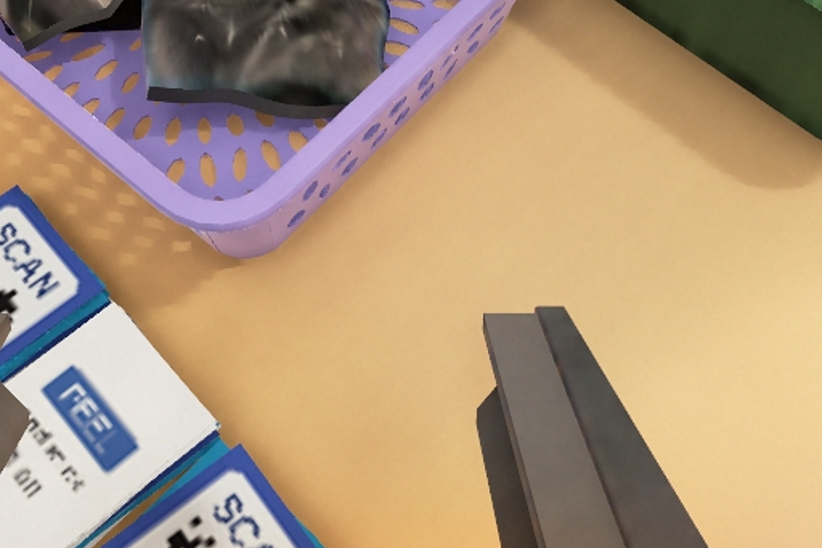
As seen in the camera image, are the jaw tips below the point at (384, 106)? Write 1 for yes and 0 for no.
1.
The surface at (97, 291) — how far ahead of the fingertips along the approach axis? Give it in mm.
117 mm.
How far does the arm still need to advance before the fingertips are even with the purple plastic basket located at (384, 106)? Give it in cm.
11.7 cm.
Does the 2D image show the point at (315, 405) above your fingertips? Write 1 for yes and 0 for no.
0.
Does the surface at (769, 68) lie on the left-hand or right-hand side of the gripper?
Right.
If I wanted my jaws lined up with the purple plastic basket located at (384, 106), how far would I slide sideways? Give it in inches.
Right by 0.9 in.
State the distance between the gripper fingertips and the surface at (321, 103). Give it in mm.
173 mm.
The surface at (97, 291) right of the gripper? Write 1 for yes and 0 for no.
0
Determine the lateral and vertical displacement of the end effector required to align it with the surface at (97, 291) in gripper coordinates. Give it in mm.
Left by 65 mm, down by 53 mm.
